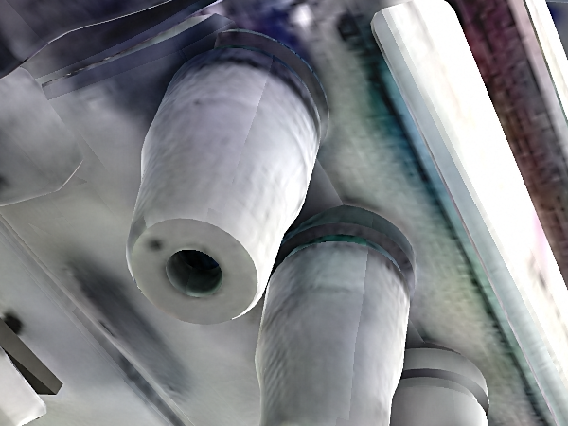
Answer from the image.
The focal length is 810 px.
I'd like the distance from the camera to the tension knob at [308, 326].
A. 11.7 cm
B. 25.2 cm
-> A.
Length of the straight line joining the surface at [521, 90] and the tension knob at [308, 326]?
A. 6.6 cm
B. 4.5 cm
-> B.
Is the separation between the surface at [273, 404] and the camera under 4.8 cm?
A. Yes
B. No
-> B.
